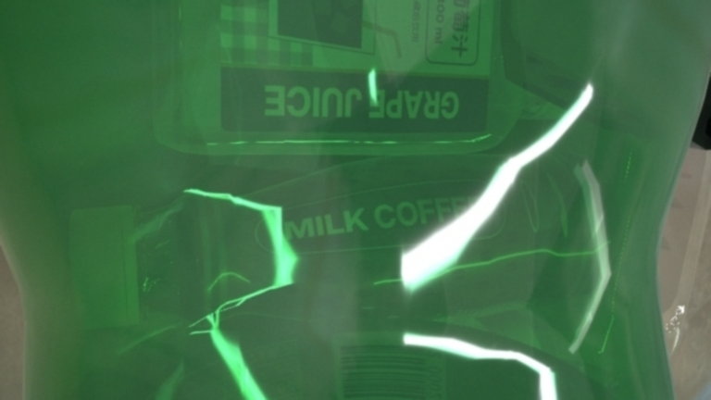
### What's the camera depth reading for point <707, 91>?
16 cm

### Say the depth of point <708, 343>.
36 cm

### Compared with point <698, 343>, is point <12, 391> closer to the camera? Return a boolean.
true

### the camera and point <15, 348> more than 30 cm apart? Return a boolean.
false

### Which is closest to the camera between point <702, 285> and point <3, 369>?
point <3, 369>

